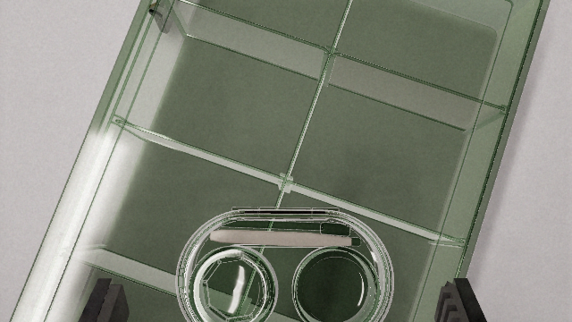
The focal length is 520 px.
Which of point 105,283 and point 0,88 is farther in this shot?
point 0,88

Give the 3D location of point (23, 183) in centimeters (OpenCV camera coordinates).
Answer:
(-10.9, 0.9, 21.6)

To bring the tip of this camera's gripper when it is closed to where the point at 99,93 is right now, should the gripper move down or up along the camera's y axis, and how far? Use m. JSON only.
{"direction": "up", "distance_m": 0.065}

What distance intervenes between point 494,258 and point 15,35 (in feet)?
0.729

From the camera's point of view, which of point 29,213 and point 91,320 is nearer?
point 91,320

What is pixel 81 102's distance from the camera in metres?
0.220

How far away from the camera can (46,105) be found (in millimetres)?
220

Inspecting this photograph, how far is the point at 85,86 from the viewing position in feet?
0.726

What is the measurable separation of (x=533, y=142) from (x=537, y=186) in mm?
18

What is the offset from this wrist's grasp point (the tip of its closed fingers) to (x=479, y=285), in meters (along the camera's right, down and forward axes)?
(0.079, 0.014, 0.073)

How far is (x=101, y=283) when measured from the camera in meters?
0.134

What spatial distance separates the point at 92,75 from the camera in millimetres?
222

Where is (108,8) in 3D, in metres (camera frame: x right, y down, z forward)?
(-0.077, -0.066, 0.225)

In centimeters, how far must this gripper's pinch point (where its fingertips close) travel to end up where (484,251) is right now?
11.0

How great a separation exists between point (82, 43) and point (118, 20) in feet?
0.060

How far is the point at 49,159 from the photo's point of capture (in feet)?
0.713

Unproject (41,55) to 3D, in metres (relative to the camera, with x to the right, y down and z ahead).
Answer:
(-0.105, -0.045, 0.223)

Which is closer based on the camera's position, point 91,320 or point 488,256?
point 91,320

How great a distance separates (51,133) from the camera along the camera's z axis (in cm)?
21.9

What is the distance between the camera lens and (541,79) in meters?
0.221

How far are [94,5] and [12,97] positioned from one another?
0.171ft

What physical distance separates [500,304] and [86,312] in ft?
0.523

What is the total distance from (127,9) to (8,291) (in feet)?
0.416

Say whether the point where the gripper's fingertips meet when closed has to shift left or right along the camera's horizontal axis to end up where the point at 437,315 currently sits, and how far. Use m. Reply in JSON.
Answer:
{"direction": "right", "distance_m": 0.040}

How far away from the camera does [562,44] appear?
222 millimetres
